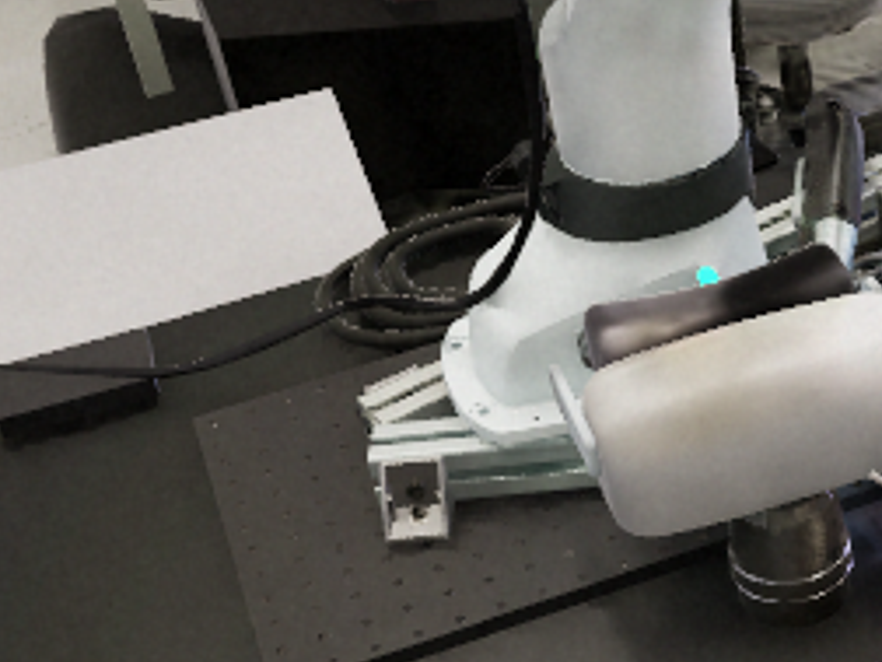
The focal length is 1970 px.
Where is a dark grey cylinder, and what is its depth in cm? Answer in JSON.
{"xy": [789, 544], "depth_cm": 108.4}
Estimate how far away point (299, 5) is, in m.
2.607
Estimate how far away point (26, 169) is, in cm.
183.9
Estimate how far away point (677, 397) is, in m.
1.027
